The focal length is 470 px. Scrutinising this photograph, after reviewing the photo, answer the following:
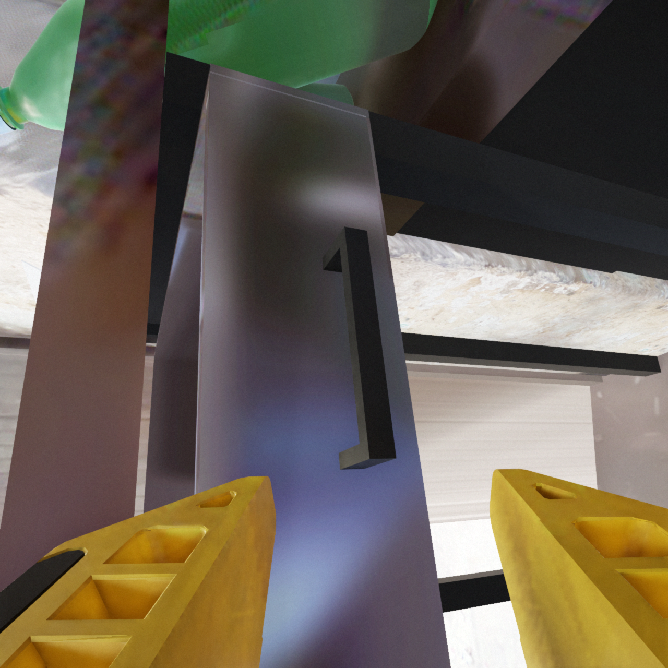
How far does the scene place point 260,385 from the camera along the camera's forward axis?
173 millimetres

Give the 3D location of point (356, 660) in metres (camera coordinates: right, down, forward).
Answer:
(0.007, 0.104, 0.150)

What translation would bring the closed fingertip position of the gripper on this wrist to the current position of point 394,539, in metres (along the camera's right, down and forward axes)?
(0.013, 0.042, 0.076)

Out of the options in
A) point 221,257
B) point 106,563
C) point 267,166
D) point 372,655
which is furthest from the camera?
point 267,166

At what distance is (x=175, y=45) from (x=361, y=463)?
0.985 ft

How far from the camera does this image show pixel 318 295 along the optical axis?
19.9cm

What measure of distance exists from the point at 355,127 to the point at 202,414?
0.565 ft

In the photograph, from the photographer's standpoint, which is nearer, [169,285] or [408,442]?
[408,442]

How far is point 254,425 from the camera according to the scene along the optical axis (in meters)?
0.167

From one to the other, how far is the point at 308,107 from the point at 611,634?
0.244 m

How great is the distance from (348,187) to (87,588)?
203 mm

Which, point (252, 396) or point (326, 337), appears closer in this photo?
point (252, 396)

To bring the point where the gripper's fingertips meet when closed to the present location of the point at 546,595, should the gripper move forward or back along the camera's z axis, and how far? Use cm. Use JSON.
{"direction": "back", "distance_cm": 2.6}

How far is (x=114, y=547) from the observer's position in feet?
0.224

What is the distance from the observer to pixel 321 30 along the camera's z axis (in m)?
0.333

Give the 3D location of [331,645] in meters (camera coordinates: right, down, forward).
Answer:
(-0.001, 0.098, 0.149)

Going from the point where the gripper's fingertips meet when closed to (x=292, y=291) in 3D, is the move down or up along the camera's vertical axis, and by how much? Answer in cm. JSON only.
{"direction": "up", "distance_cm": 4.9}

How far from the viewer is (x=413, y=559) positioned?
6.70 inches

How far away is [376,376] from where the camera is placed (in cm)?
16.6

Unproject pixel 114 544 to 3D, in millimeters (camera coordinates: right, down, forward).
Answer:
(-32, 31, 69)

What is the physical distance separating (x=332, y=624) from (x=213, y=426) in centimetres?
7.4

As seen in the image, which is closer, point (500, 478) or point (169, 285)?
point (500, 478)

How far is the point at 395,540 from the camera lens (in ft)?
0.559

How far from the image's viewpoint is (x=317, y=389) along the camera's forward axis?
18.2 centimetres

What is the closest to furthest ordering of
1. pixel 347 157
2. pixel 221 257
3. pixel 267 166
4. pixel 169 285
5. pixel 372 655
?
pixel 372 655 < pixel 221 257 < pixel 267 166 < pixel 347 157 < pixel 169 285

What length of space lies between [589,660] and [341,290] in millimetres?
161

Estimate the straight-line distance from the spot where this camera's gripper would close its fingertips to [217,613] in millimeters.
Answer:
40
